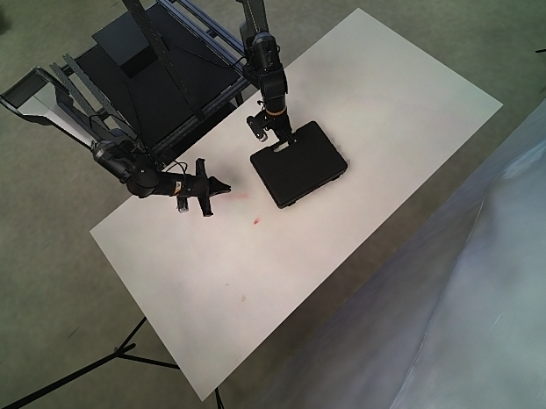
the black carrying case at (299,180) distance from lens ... 29 inches
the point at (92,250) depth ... 63 inches
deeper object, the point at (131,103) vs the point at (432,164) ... The point at (131,103)
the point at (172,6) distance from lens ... 43 inches
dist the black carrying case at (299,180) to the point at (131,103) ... 33 inches
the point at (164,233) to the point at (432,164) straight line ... 38 inches
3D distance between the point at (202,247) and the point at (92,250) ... 53 inches
